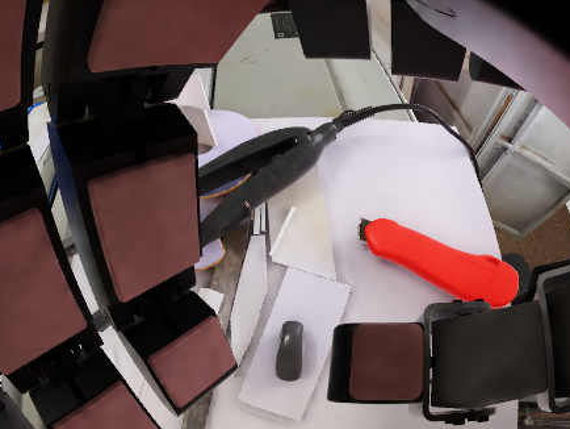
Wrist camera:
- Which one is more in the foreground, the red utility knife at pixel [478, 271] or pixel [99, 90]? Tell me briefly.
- Pixel [99, 90], by the look of it.
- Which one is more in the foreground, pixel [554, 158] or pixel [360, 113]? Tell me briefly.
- Pixel [360, 113], by the look of it.
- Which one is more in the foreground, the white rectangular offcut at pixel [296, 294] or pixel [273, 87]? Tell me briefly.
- The white rectangular offcut at pixel [296, 294], by the look of it.
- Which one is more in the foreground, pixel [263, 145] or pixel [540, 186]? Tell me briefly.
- Pixel [263, 145], by the look of it.
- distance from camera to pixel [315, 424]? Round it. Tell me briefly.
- 18 cm from the camera.
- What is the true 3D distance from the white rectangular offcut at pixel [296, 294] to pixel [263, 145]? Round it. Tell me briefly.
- About 13 cm.
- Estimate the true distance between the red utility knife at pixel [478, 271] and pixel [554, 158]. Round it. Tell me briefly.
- I'd say 122 cm.
